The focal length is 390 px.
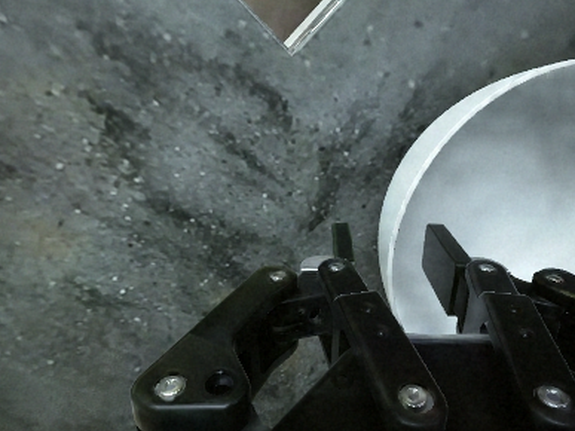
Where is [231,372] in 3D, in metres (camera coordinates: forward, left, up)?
(0.083, 0.012, -0.033)

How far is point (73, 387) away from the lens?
0.255 metres

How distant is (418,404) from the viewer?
6.8 cm

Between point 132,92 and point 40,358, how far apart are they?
169mm

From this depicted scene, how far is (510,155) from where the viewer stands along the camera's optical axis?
0.233 m

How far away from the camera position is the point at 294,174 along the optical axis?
0.224 meters

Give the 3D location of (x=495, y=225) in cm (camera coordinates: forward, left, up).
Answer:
(24.9, -13.6, -0.6)

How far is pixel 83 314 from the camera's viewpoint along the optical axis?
238 millimetres

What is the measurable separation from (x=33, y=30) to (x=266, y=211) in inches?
5.43

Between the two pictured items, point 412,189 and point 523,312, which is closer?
point 523,312

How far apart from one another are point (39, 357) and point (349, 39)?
0.838 ft

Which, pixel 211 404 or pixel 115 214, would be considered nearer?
pixel 211 404

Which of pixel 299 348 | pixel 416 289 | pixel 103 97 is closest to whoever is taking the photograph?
pixel 103 97

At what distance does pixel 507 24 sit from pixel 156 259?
235mm

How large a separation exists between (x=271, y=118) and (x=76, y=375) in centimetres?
19.8

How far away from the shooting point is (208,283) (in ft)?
0.792

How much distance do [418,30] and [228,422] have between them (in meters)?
0.205

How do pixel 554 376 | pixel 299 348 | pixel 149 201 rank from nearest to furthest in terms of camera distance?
pixel 554 376, pixel 149 201, pixel 299 348

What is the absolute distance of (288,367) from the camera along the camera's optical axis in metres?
0.271

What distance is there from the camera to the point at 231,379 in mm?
82

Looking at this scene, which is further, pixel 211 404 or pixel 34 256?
pixel 34 256

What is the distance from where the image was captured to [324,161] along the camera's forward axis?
0.734ft

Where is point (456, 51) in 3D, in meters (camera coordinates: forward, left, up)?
(0.211, -0.093, 0.090)
